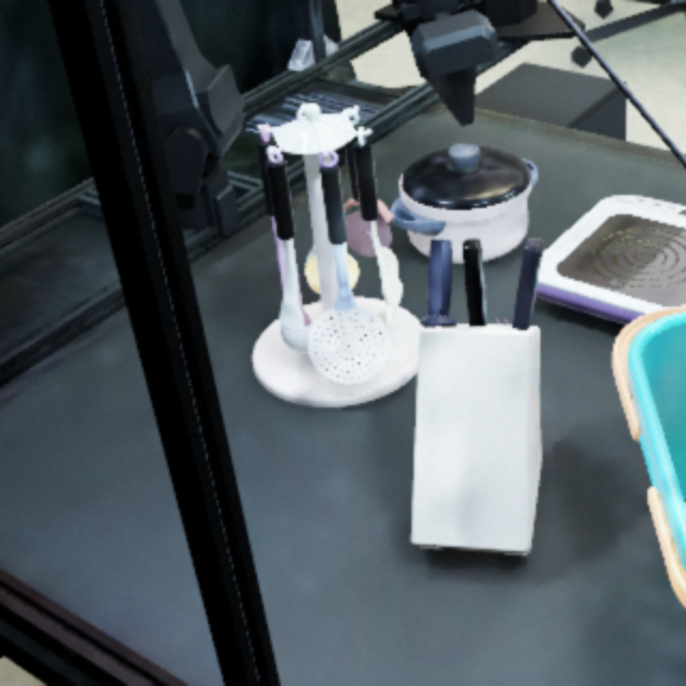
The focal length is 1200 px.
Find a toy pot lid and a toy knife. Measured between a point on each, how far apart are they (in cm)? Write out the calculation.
Toy pot lid: at (457, 179), depth ≈ 102.8 cm
Toy knife: at (474, 266), depth ≈ 73.6 cm
Gap across the image ≈ 9.4 cm
Depth gap = 102.8 - 73.6 = 29.2 cm
Distance = sqrt(gap across the image^2 + depth gap^2) = sqrt(9.4^2 + 29.2^2) = 30.7 cm
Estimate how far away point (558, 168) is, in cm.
117.6
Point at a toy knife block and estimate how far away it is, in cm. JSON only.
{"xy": [481, 444], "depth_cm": 72.9}
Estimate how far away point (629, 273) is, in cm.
95.0
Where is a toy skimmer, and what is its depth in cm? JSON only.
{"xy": [333, 189], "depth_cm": 82.0}
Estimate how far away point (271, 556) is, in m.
0.776
